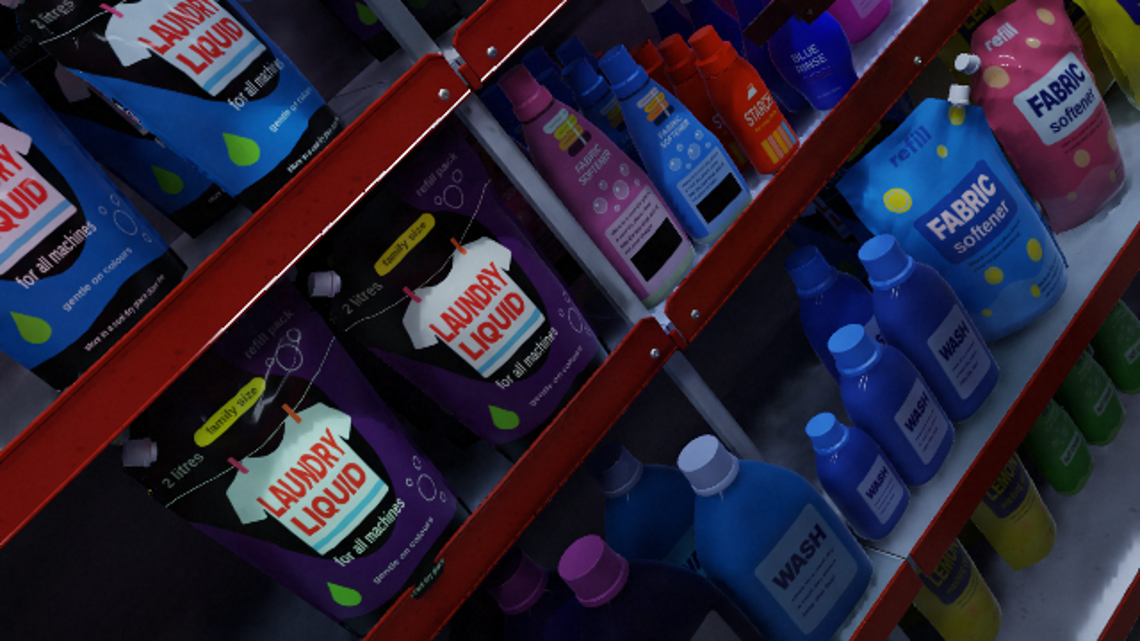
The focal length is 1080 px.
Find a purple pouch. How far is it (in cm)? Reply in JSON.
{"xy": [326, 481], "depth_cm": 87.8}
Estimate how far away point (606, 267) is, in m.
1.038
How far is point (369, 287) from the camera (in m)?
0.923
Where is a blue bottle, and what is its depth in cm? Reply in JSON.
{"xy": [953, 351], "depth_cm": 113.9}
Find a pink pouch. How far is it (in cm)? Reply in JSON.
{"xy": [1039, 105], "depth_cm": 123.5}
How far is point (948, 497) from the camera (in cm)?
110.3
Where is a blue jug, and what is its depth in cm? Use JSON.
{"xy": [784, 542], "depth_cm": 101.2}
